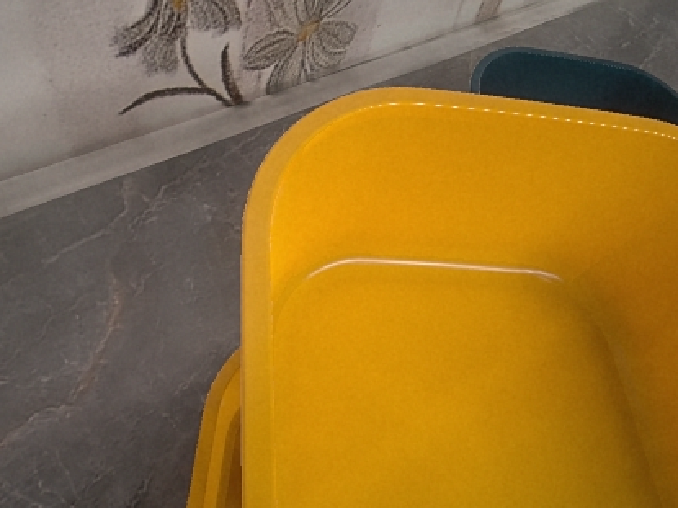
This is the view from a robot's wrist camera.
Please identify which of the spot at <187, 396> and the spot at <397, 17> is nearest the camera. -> the spot at <187, 396>
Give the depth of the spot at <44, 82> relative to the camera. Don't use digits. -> two hundred seventy-eight millimetres
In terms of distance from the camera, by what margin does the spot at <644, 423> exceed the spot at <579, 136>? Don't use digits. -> twenty-eight millimetres
